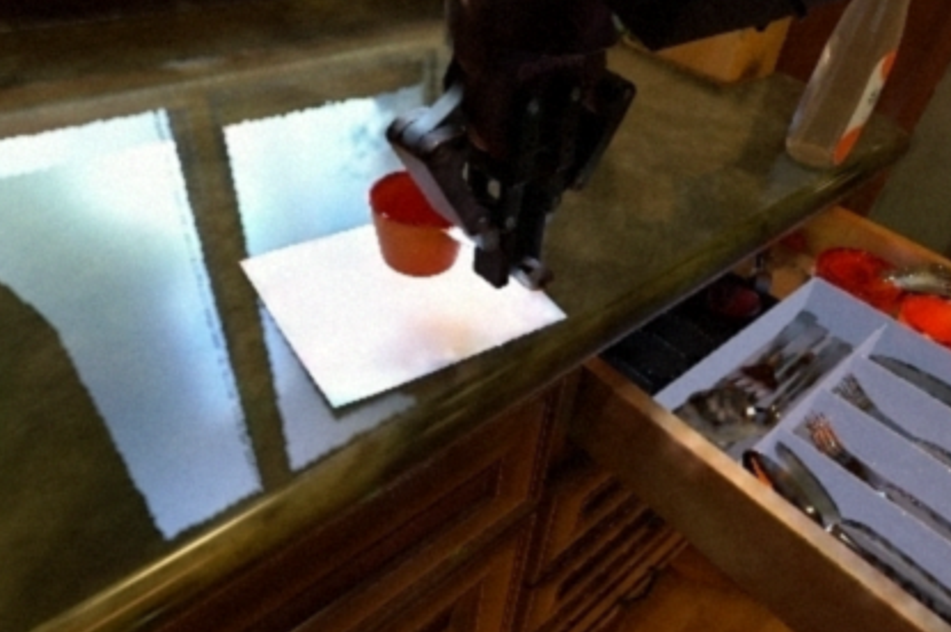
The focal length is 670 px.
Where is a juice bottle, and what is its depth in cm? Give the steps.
Position in the image: (865, 42)
Edge pixels: (820, 57), (881, 85)
Apparent span = sqrt((881 - 820)^2 + (85 - 57)^2) = 67 px
Real span: about 5.7 cm
Distance from the camera = focal length * real span / apparent span = 670 * 5.7 / 67 = 57.0 cm
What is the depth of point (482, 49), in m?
0.250
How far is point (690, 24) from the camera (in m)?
0.174
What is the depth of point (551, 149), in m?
0.307
